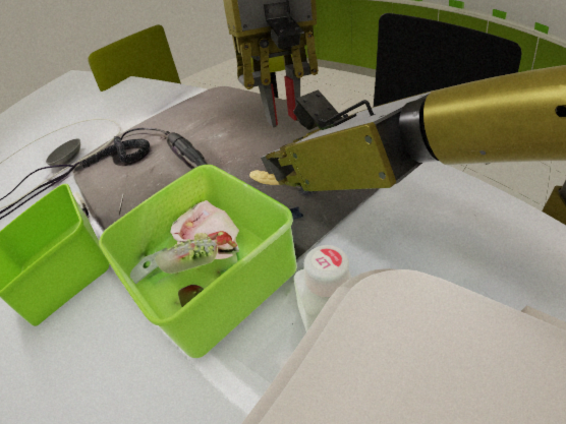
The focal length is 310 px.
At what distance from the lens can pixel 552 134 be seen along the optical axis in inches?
3.83

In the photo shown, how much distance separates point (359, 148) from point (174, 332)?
0.565 feet

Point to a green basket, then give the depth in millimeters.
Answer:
(55, 238), 354 millimeters

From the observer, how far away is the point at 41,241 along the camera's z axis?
0.339 meters

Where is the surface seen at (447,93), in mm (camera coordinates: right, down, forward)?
(91, -68, 146)

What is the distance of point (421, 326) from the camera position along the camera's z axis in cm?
10.3

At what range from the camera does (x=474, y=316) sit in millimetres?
102

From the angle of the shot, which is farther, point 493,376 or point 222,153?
point 222,153

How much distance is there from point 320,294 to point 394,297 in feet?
0.266

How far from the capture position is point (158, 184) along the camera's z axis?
1.355ft

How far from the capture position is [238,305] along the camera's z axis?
23.2cm

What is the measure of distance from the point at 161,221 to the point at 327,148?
187 millimetres

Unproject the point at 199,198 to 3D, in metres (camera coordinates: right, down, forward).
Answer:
(-0.091, -0.015, 0.323)

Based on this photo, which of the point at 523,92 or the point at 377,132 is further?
the point at 377,132

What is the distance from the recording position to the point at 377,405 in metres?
0.084

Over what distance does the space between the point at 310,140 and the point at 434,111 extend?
8.8 centimetres

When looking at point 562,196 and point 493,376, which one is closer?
point 493,376

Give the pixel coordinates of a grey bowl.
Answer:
[68, 147]

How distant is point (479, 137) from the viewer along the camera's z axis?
0.131 metres
